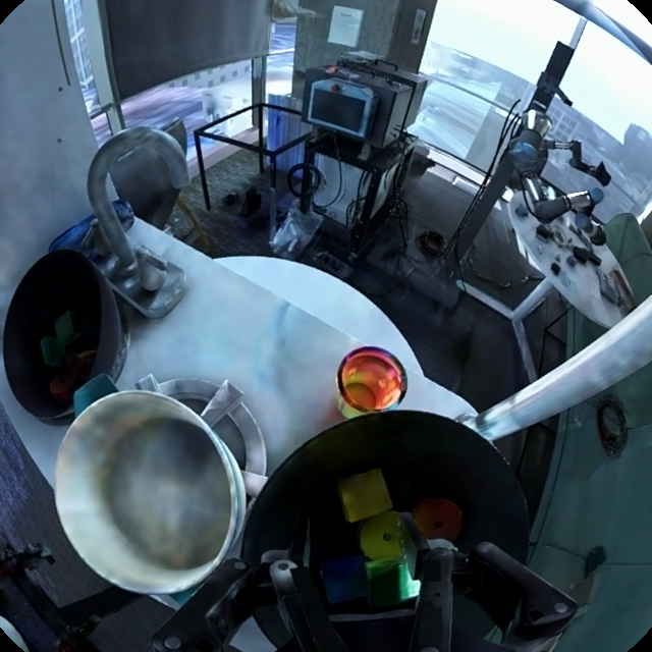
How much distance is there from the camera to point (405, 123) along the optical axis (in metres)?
1.349

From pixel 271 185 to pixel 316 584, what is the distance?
172.7 cm

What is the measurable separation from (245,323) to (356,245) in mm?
1542

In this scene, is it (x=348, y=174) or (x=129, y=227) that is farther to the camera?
(x=348, y=174)

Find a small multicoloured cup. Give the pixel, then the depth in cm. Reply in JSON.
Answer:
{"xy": [368, 389], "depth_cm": 26.6}

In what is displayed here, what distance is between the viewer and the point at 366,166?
130.5 cm

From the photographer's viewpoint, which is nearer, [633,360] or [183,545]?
[633,360]

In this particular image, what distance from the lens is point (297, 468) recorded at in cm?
16.8

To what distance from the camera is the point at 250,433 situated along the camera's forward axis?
0.739 feet

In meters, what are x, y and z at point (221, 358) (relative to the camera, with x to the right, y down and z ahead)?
(-0.095, 0.029, 0.268)

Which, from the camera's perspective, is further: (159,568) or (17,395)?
(17,395)

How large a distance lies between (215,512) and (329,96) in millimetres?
1460

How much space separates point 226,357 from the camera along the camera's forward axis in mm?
269

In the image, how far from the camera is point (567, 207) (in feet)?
2.676

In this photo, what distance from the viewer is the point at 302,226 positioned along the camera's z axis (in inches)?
70.61

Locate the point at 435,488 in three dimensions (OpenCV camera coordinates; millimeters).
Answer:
(81, 120, 194)

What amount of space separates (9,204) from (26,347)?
0.165m

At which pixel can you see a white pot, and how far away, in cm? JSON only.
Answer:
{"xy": [182, 485], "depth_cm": 18.3}

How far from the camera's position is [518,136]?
1012mm
